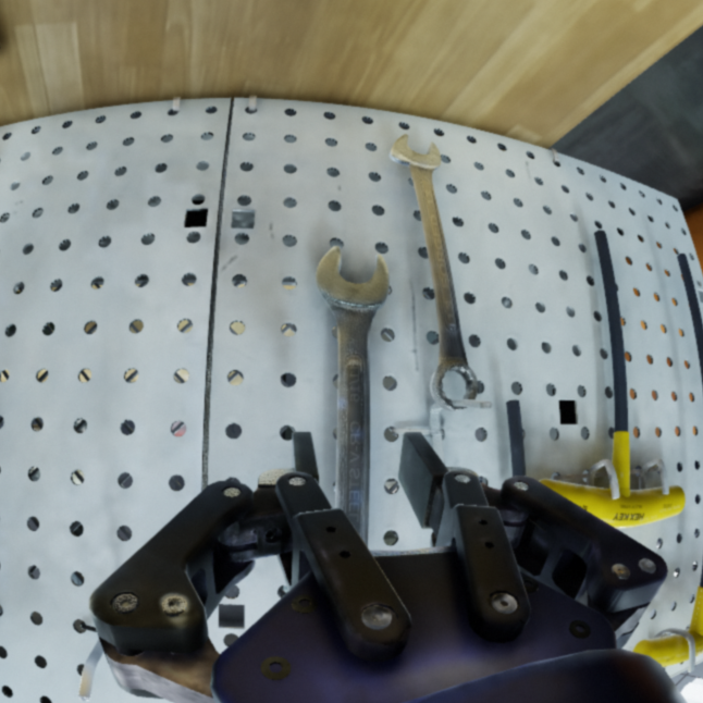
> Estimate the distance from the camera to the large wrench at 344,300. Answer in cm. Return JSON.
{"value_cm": 20}
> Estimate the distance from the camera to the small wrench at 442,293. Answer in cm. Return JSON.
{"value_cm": 20}
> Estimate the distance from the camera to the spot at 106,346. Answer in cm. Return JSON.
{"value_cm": 19}
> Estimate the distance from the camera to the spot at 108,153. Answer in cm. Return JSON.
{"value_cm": 22}
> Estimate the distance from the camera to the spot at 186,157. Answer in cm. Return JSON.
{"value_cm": 23}
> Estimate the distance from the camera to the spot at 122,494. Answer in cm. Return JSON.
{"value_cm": 17}
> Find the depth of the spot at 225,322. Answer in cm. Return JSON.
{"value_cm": 20}
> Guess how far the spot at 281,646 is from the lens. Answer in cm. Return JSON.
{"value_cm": 6}
